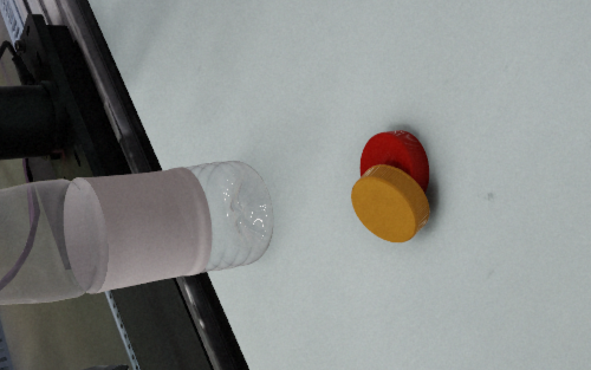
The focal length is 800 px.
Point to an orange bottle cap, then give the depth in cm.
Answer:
[395, 203], 37.9 cm

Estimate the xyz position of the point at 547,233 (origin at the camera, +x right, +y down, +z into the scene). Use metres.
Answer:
(0.108, 0.021, 0.332)

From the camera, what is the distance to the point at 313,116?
457mm

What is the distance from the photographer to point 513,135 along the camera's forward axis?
34.1 centimetres

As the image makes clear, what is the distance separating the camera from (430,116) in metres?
0.381

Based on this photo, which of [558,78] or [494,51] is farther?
[494,51]

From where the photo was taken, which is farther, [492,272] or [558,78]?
[492,272]

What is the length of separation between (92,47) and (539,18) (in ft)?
1.593

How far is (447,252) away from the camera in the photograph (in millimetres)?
381

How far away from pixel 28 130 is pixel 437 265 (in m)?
0.407

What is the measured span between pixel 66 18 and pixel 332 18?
1.320 feet

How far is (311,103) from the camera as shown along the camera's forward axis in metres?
0.457

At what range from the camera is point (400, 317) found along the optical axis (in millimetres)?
414

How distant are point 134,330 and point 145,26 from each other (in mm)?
252

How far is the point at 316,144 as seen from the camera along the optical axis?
45.8 cm

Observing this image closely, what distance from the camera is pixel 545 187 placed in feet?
1.083

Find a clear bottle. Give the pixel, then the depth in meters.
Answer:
(44, 245), 0.415 meters

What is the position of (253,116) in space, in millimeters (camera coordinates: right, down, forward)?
(-26, -44, 508)
